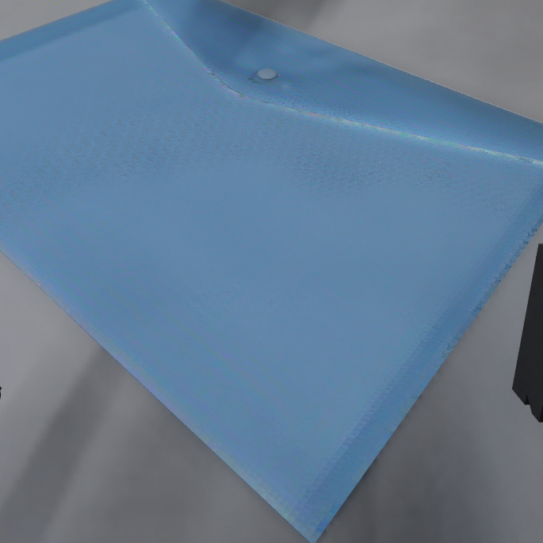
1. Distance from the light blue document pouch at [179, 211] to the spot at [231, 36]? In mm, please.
163 mm
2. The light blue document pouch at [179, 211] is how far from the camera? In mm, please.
211 mm
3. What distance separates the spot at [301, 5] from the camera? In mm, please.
364 mm
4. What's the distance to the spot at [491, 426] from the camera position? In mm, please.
153 mm
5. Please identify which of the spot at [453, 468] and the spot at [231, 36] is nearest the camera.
The spot at [453, 468]
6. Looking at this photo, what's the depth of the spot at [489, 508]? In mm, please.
137 mm
